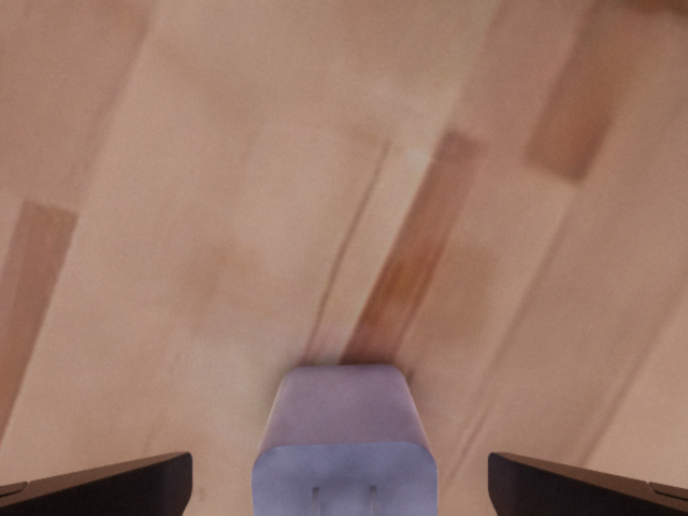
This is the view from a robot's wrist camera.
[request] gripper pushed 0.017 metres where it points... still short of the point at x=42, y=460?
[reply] yep
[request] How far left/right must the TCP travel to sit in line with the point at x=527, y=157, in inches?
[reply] 2.3 inches to the right
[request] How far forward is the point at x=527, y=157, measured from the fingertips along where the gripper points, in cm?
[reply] 2.8 centimetres
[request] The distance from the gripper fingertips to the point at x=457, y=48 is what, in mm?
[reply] 120 millimetres
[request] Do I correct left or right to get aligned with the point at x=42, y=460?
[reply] left
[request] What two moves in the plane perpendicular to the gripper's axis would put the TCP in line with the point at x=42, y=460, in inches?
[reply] 4.0 inches to the left, 0.7 inches down
